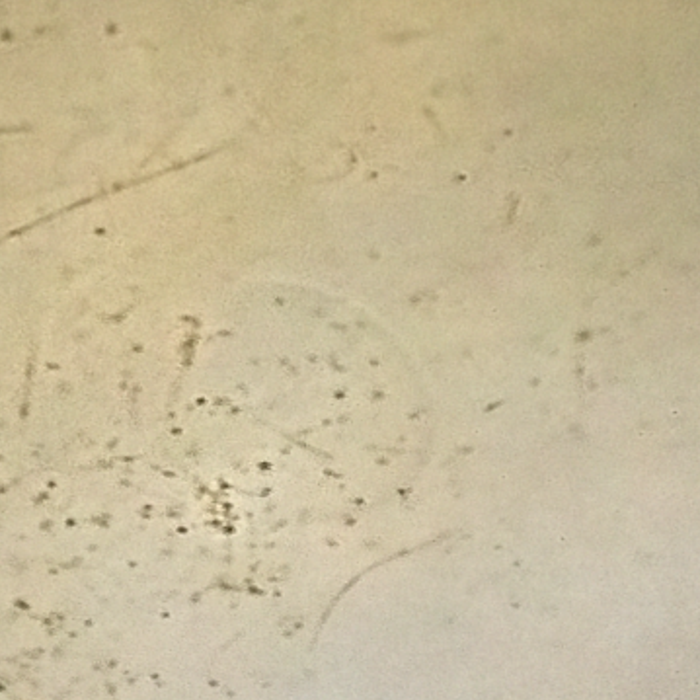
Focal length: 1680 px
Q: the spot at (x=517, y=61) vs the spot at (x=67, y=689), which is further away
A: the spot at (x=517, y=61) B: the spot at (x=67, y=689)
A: B
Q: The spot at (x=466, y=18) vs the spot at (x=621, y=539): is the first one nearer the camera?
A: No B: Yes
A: B
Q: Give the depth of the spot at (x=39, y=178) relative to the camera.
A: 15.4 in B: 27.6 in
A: A
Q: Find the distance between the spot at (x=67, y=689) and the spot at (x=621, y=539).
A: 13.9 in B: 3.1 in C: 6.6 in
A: C
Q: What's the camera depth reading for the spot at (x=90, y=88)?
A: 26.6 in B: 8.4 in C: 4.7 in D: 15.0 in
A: D
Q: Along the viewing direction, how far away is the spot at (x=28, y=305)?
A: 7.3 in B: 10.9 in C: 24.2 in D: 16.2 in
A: D
